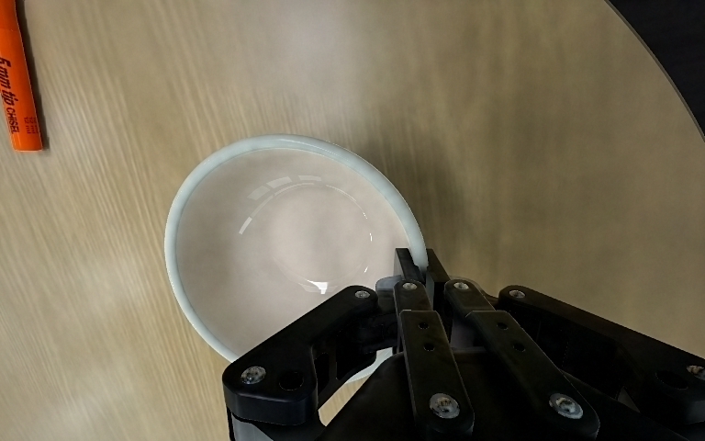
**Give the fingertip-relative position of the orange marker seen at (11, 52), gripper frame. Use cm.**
28.3 centimeters to the left, 11.7 centimeters up, 12.1 centimeters forward

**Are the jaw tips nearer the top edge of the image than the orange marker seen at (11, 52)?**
no

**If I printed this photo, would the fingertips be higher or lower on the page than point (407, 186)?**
lower

